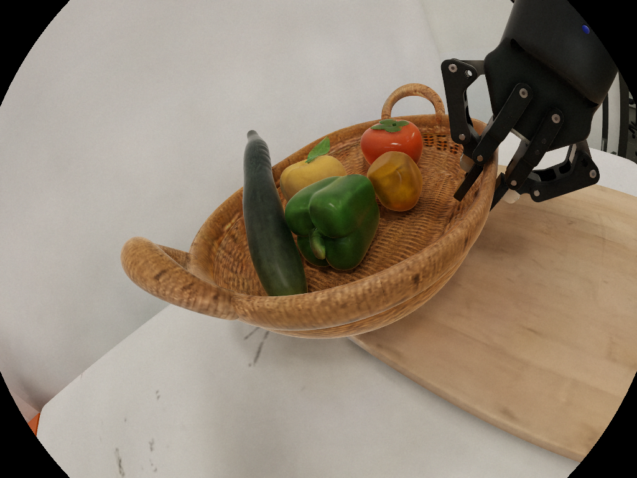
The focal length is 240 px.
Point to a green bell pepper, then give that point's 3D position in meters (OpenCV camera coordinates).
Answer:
[322,231], at (0.003, -0.006, 0.178)

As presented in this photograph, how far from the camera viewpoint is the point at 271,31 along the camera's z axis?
0.40 m

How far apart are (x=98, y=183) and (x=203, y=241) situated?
1.188 feet

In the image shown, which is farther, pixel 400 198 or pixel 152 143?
pixel 152 143

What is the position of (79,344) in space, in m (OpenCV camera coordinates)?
(-0.608, 0.268, 0.338)

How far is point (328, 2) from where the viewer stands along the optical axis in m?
0.43

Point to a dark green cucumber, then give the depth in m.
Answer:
(262, 224), 0.186 m

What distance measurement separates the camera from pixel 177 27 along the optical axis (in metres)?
0.29

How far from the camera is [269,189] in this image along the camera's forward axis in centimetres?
21.8

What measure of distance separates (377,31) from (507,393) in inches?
34.55

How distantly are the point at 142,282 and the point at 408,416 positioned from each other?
180mm

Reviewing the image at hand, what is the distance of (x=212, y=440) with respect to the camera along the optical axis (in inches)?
5.62

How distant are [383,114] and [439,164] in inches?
4.69

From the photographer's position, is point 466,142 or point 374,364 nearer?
point 466,142

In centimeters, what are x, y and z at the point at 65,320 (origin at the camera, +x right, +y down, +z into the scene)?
(-61.0, 19.7, 31.0)

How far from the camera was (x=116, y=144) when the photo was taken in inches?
12.45

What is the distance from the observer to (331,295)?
0.291ft

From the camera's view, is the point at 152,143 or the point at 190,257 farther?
the point at 152,143

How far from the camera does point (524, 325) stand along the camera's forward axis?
0.12 metres
